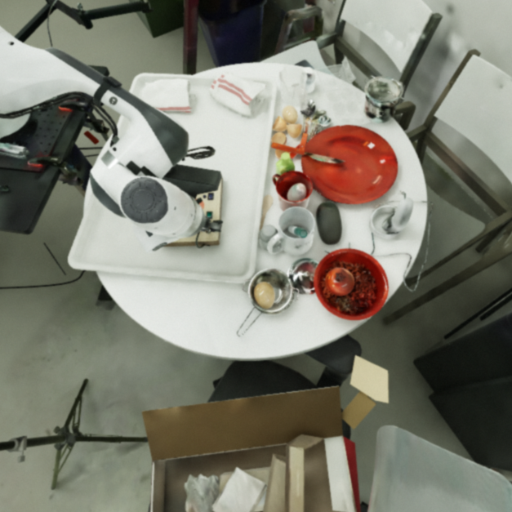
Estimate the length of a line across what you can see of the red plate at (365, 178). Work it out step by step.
True span ≈ 25.6 cm
Endpoints: (301, 164), (397, 164)
Span in pixels = 397 - 301 = 96 px
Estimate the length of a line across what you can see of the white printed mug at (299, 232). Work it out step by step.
True span ≈ 8.1 cm
Endpoints: (278, 229), (313, 234)
Span in pixels = √((313 - 278)² + (234 - 229)²) = 35 px
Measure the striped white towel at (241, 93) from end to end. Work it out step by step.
True span ≈ 15.8 cm
Endpoints: (214, 80), (262, 103)
Span in pixels = √((262 - 214)² + (103 - 80)²) = 53 px
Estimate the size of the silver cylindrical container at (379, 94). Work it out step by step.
True span ≈ 10.2 cm
Endpoints: (365, 91), (403, 91)
Span in pixels = 403 - 365 = 38 px
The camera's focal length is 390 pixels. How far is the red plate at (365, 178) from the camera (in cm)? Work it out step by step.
Depth = focal length × true span / span in pixels = 390 × 25.6 / 96 = 104.0 cm
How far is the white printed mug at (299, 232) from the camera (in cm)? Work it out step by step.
Depth = focal length × true span / span in pixels = 390 × 8.1 / 35 = 90.3 cm
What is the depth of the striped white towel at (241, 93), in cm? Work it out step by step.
Depth = focal length × true span / span in pixels = 390 × 15.8 / 53 = 116.3 cm
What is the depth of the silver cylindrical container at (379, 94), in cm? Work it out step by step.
Depth = focal length × true span / span in pixels = 390 × 10.2 / 38 = 104.7 cm
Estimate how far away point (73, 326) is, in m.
1.615
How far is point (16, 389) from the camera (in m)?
1.503
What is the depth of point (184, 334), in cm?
87.5
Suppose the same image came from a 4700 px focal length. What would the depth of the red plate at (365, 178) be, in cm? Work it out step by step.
Depth = focal length × true span / span in pixels = 4700 × 25.6 / 96 = 1253.3 cm
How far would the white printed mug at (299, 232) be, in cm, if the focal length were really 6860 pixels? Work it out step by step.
Depth = focal length × true span / span in pixels = 6860 × 8.1 / 35 = 1587.6 cm
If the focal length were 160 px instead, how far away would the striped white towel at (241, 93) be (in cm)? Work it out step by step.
Depth = focal length × true span / span in pixels = 160 × 15.8 / 53 = 47.7 cm
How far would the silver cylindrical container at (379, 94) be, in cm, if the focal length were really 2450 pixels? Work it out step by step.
Depth = focal length × true span / span in pixels = 2450 × 10.2 / 38 = 657.6 cm
